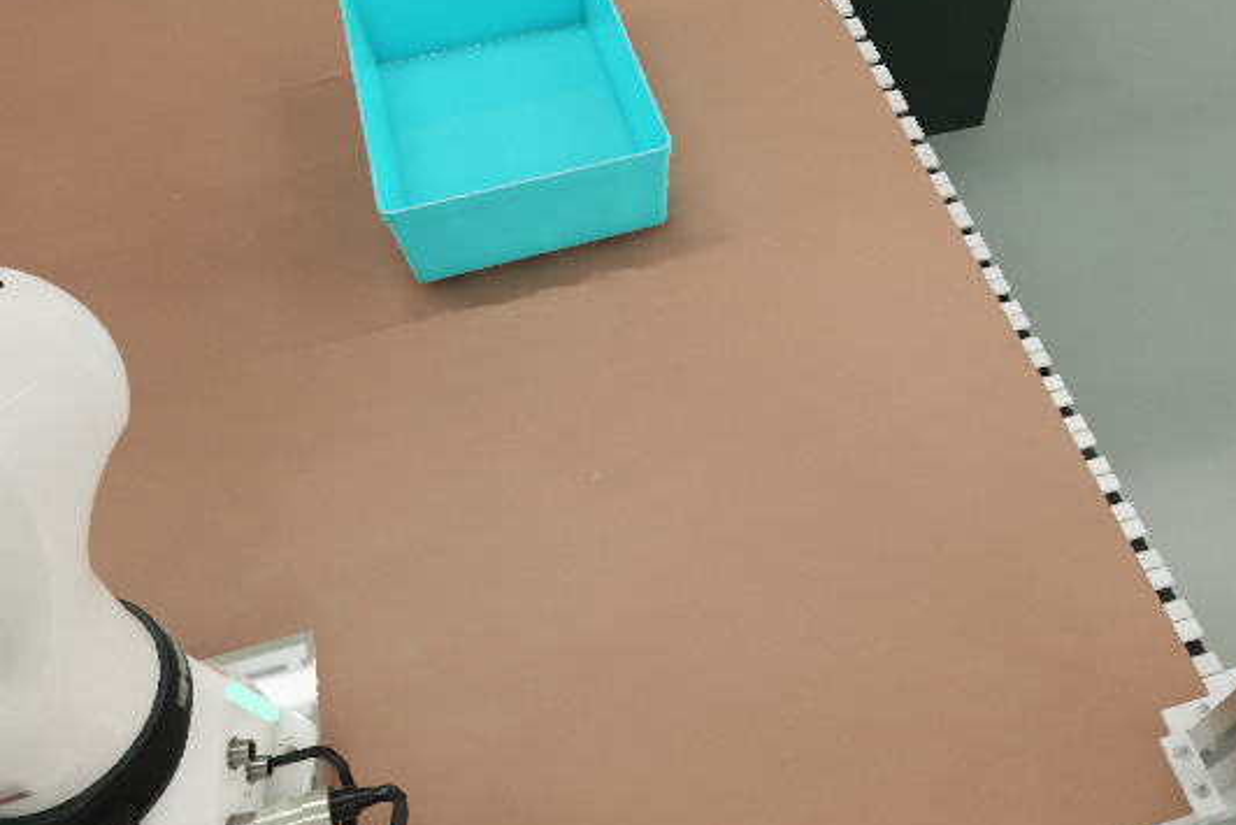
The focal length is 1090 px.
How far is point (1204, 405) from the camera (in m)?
1.747
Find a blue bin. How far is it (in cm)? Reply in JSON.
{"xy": [500, 115], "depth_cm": 107.1}
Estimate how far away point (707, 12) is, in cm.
117.3
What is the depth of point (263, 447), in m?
0.848
